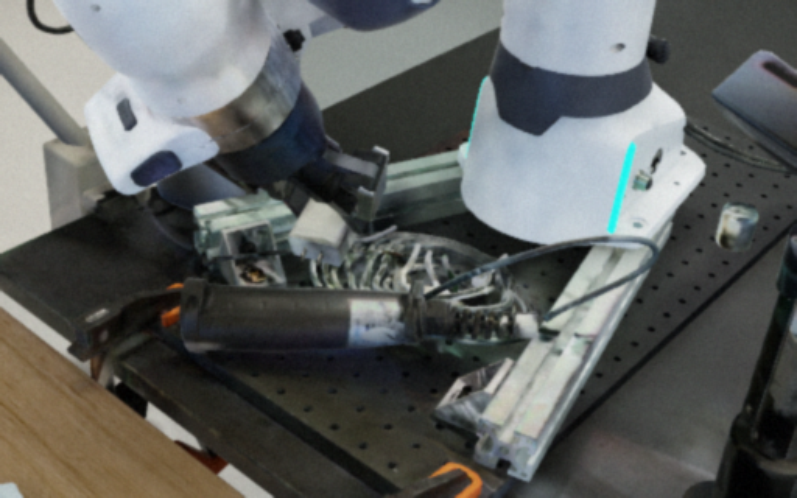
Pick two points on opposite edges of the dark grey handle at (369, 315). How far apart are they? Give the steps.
Actual size ≈ 24.8 cm
Edge pixels: (179, 315), (537, 315)
Size in the image = 537 - 179 = 358 px
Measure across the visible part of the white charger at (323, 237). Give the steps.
Actual size ≈ 4.3 cm
Edge pixels: (296, 222), (347, 251)
Size in the image = sqrt((347 - 296)^2 + (251 - 222)^2) = 59 px
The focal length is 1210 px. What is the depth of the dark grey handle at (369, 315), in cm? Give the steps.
Depth = focal length * actual size / size in the image = 1210 * 24.8 / 358 = 83.8 cm
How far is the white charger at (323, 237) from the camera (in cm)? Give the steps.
Depth = focal length * actual size / size in the image = 1210 * 4.3 / 59 = 88.2 cm
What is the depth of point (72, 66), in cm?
271.0
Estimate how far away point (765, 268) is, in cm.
103.2
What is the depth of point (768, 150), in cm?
64.6
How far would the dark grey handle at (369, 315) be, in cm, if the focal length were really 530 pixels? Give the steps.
Depth = focal length * actual size / size in the image = 530 * 24.8 / 358 = 36.7 cm
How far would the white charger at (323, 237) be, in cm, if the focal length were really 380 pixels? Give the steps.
Depth = focal length * actual size / size in the image = 380 * 4.3 / 59 = 27.7 cm
